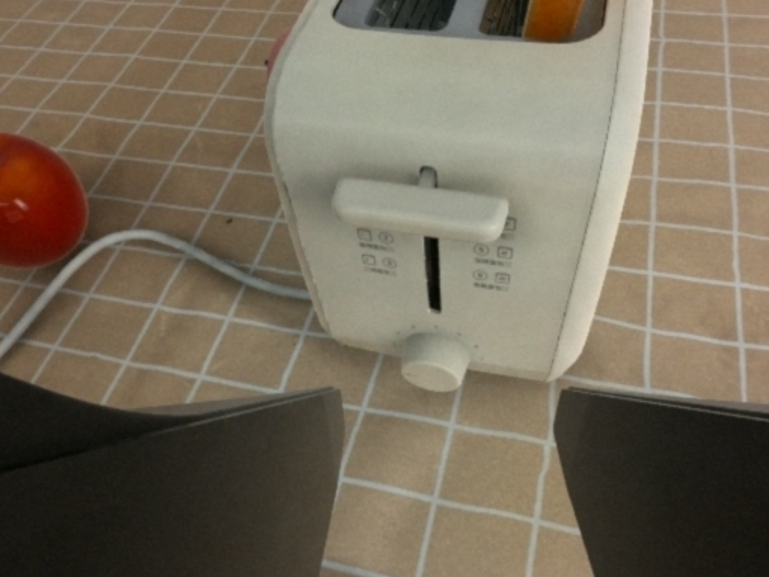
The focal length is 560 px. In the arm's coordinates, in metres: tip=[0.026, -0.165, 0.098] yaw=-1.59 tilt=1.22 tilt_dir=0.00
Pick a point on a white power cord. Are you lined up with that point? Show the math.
White power cord: at (210, 261)
Where the gripper would land if it went straight down: (460, 558)
Offset right in the image ≈ -0.144 m
Offset up in the image ≈ 0.170 m
Image right, in the arm's axes = (cos(yaw), sin(yaw)) = (cos(-1.59), sin(-1.59)) = (-0.019, -1.000)
Image up, in the arm's axes = (-sin(yaw), cos(yaw)) = (1.000, -0.019)
Move = offset right × image right + offset up × image up = -0.144 × (-0.019, -1.000) + 0.170 × (1.000, -0.019) = (0.173, 0.141) m
Target = tip + move = (0.026, -0.165) + (0.173, 0.141) = (0.199, -0.024) m
Distance to move = √(0.173² + 0.141²) = 0.223 m
Lined up (within 0.02 m)? 0.223 ≥ 0.02, so no
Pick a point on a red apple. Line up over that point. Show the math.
Red apple: at (33, 216)
Where the gripper would land if it went straight down: (460, 558)
Offset right in the image ≈ -0.237 m
Offset up in the image ≈ 0.181 m
Image right, in the arm's axes = (cos(yaw), sin(yaw)) = (cos(-1.59), sin(-1.59)) = (-0.019, -1.000)
Image up, in the arm's axes = (-sin(yaw), cos(yaw)) = (1.000, -0.019)
Move = offset right × image right + offset up × image up = -0.237 × (-0.019, -1.000) + 0.181 × (1.000, -0.019) = (0.186, 0.234) m
Target = tip + move = (0.026, -0.165) + (0.186, 0.234) = (0.212, 0.069) m
Distance to move = √(0.186² + 0.234²) = 0.299 m
Already lined up (within 0.02 m)? 0.299 ≥ 0.02, so no
